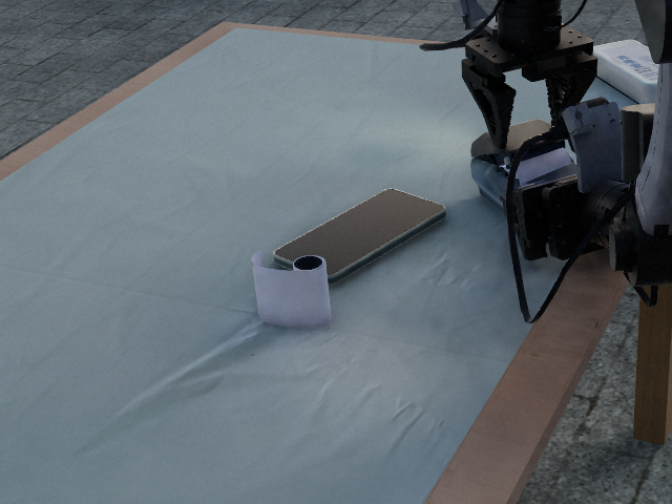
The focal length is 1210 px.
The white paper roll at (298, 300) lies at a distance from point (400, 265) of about 13.3 cm.
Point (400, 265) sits 111.2 cm from the camera.
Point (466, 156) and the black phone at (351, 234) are 22.0 cm apart.
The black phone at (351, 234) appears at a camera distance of 114.7 cm.
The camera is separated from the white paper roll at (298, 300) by 101.9 cm.
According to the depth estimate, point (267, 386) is 95.9 cm from the camera.
